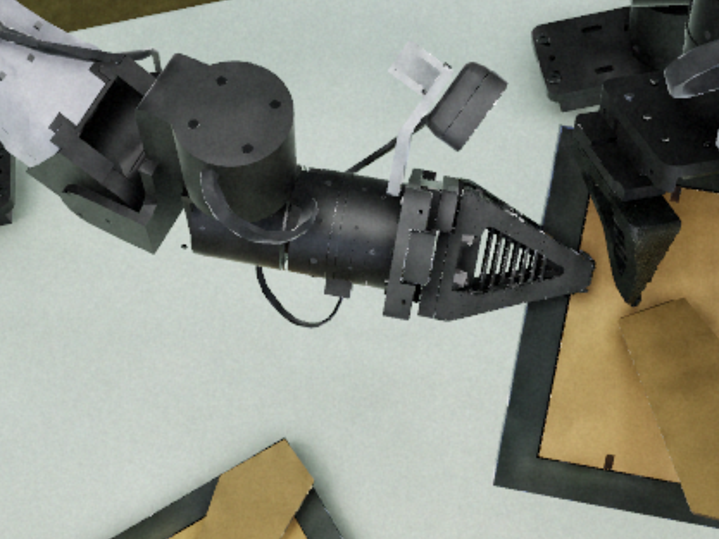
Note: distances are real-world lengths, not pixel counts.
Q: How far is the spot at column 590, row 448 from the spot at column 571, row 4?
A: approximately 0.453 m
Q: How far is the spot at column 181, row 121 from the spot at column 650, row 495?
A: approximately 0.312 m
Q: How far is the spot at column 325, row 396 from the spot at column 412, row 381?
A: approximately 0.062 m
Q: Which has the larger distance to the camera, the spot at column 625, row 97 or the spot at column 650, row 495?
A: the spot at column 650, row 495
